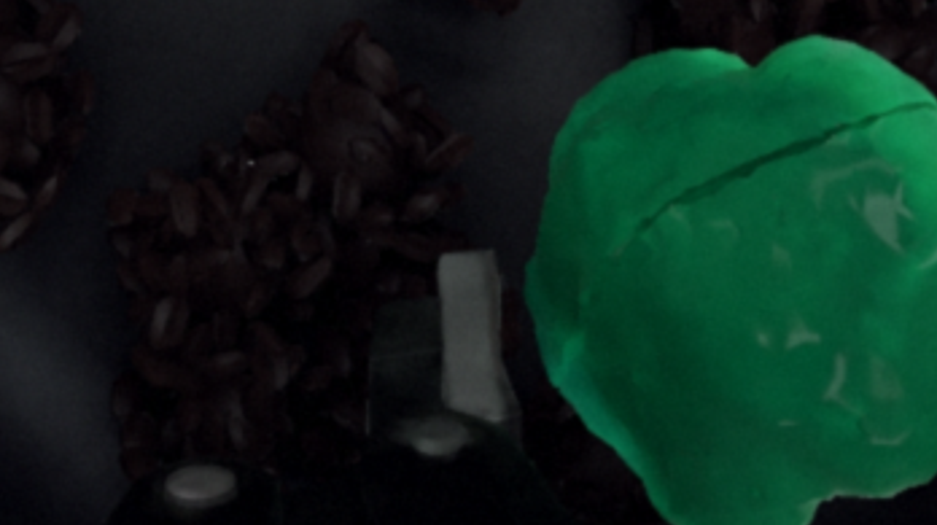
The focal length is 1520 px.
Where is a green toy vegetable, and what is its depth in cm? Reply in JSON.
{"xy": [693, 337], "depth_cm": 14.3}
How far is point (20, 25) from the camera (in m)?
0.252
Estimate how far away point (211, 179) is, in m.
0.256
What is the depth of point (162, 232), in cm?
24.7
